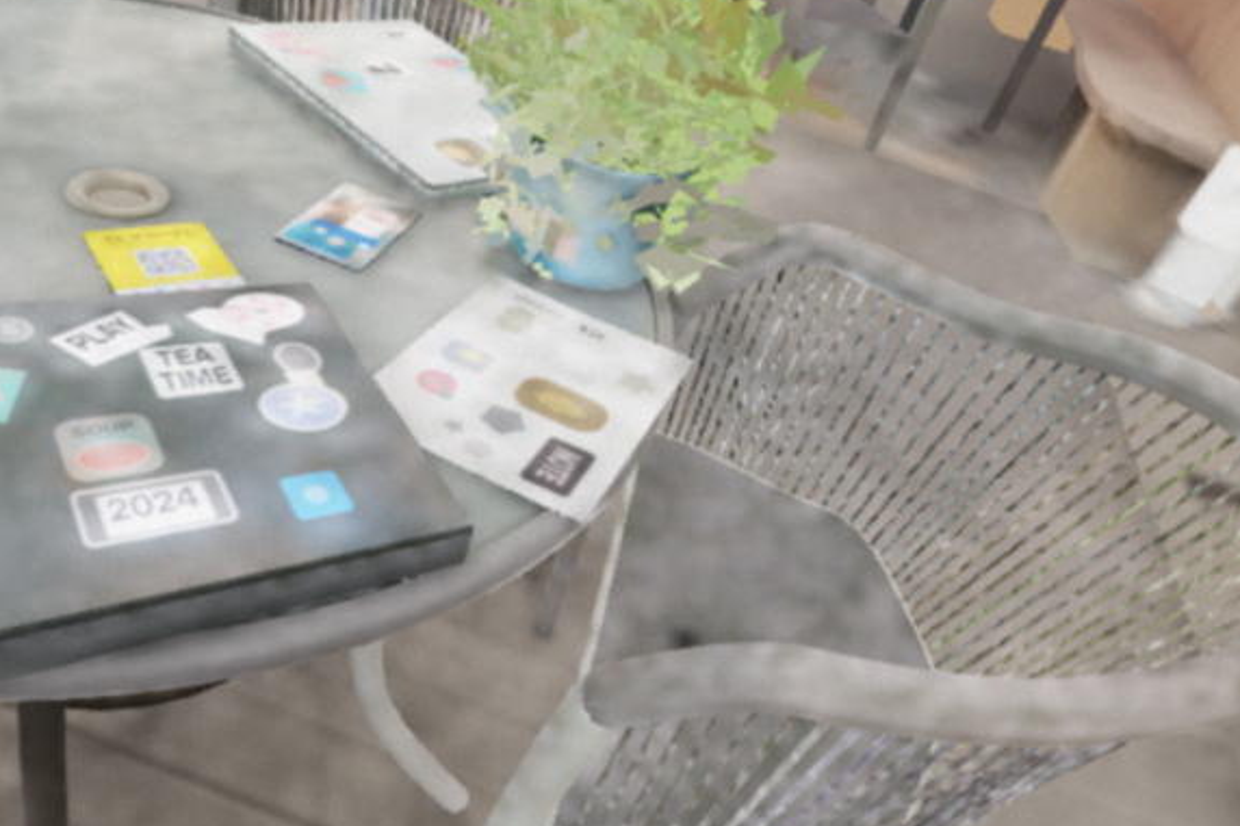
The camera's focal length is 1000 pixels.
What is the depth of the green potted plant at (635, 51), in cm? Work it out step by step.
Actual size ≈ 21.7 cm
Edge pixels: (468, 57), (778, 46)
Apparent size = √((778 − 468)² + (57 − 46)²) = 310 px
Distance = focal length × actual size / apparent size = 1000 × 21.7 / 310 = 70.0 cm
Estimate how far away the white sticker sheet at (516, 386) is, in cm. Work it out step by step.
Actual size ≈ 16.3 cm
Edge pixels: (418, 340), (639, 443)
Apparent size = √((639 − 418)² + (443 − 340)²) = 244 px
Distance = focal length × actual size / apparent size = 1000 × 16.3 / 244 = 66.8 cm
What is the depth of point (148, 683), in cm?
44.1
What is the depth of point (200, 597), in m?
0.438
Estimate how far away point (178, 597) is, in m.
0.431
